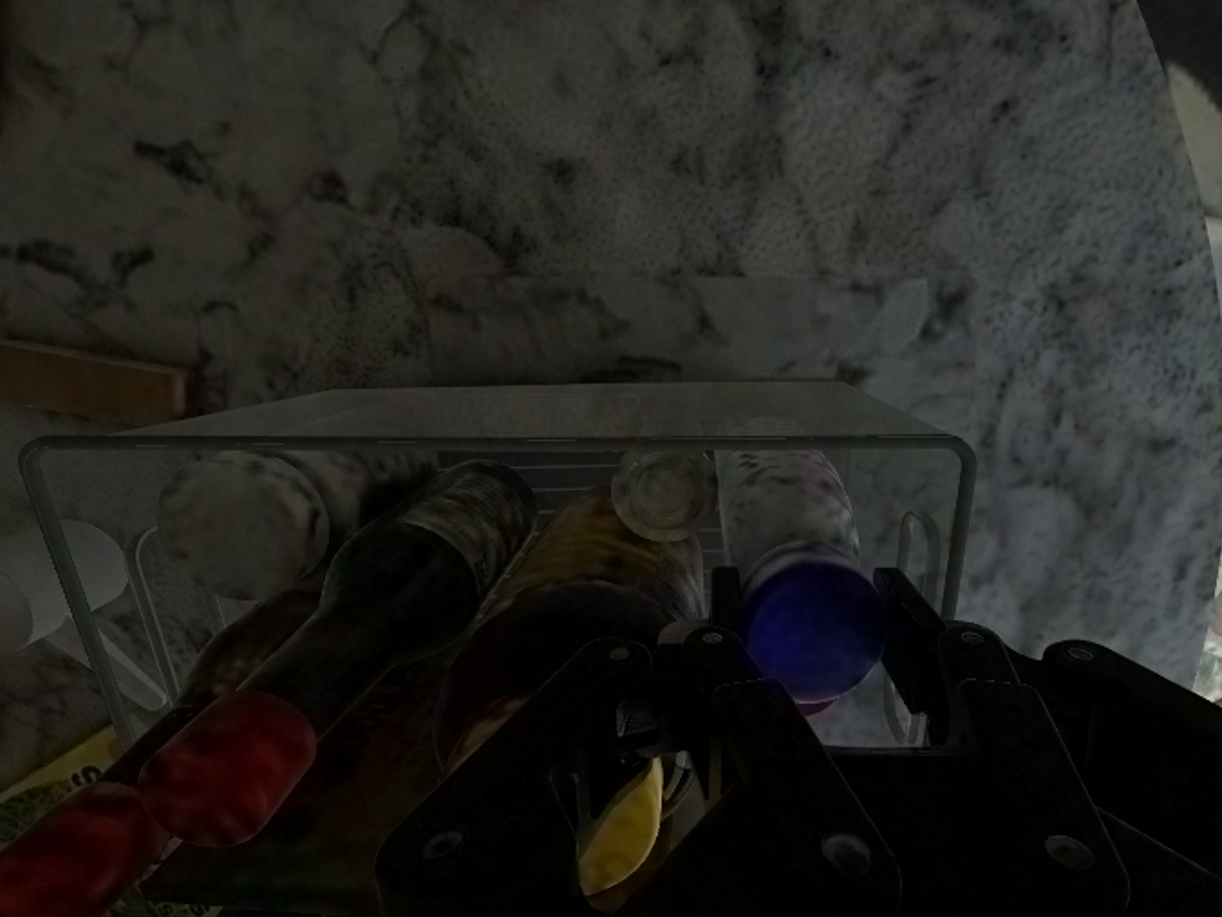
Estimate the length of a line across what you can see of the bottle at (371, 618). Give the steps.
Actual size ≈ 16.9 cm
Opposite edges: (162, 828), (518, 472)
Size in pixels = √((518 − 162)² + (828 − 472)²) = 503 px
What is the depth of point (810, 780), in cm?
7.9
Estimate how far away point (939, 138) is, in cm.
24.9
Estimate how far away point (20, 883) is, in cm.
13.2
